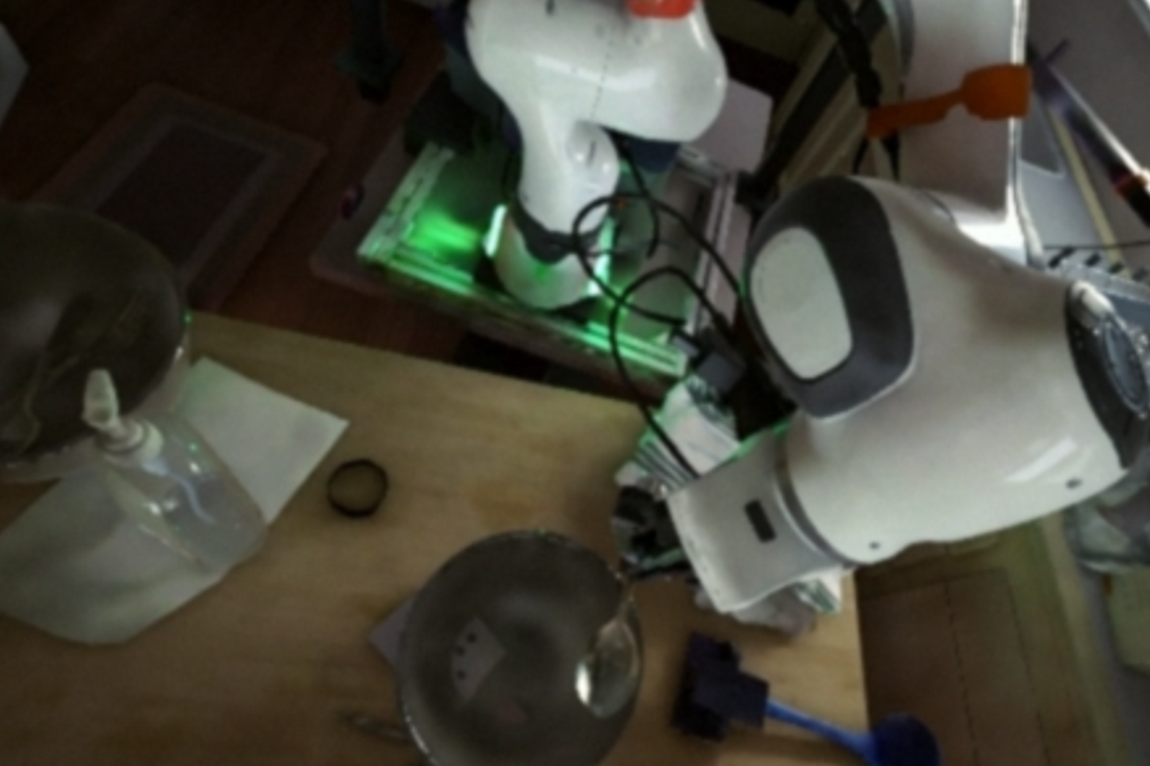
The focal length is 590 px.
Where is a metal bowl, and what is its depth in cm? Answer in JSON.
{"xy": [531, 573], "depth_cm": 62.0}
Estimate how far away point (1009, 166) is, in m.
0.317
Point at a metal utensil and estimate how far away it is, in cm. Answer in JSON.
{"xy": [615, 662], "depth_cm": 44.5}
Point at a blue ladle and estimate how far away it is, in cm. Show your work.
Pixel: (720, 699)
Edge pixels: (680, 680), (942, 760)
Span in the image = √((942 − 680)² + (760 − 680)²) = 274 px
Actual span ≈ 31.3 cm
Depth = focal length × actual span ÷ span in the image = 590 × 31.3 ÷ 274 = 67.4 cm
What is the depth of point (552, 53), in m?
0.525
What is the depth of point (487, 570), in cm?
59.5
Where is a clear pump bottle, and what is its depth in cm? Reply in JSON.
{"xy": [137, 470], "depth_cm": 40.7}
